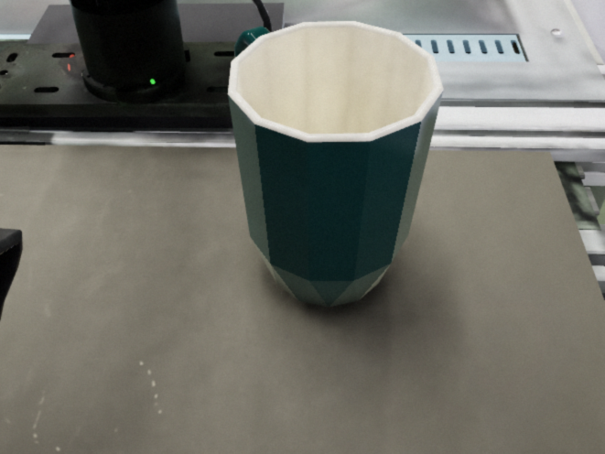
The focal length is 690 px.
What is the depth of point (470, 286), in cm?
33.2
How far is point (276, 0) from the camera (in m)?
0.55
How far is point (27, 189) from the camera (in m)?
0.40
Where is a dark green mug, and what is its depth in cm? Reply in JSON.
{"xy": [335, 119], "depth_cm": 32.9}
